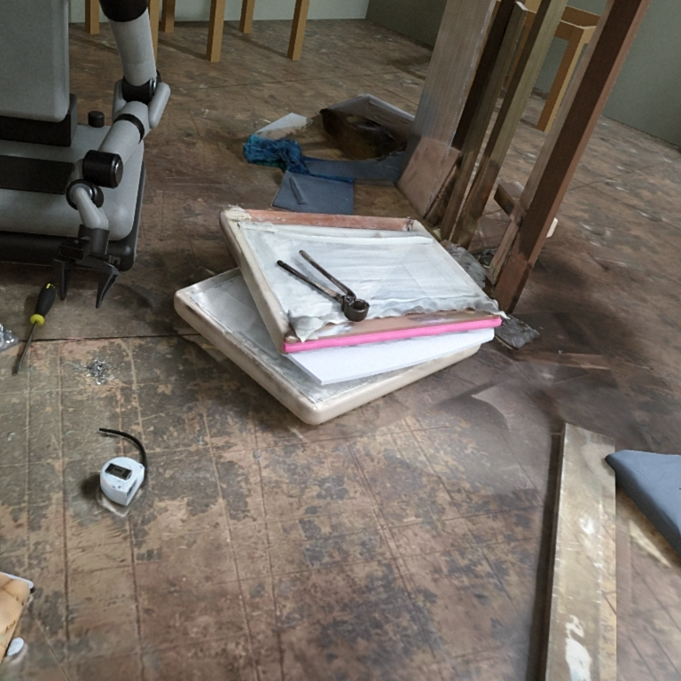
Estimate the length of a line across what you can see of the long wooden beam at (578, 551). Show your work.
True size ≈ 10.6 cm
Edges: (550, 551), (615, 551)
Apparent size = 615 − 550 = 65 px
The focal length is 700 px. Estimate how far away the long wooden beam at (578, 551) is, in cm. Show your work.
Distance = focal length × true size / apparent size = 700 × 10.6 / 65 = 114.2 cm
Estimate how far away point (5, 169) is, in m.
1.46
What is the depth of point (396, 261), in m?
1.54
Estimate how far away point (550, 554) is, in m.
1.13
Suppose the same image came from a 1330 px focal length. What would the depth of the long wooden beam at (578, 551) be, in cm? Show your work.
Distance = focal length × true size / apparent size = 1330 × 10.6 / 65 = 216.9 cm
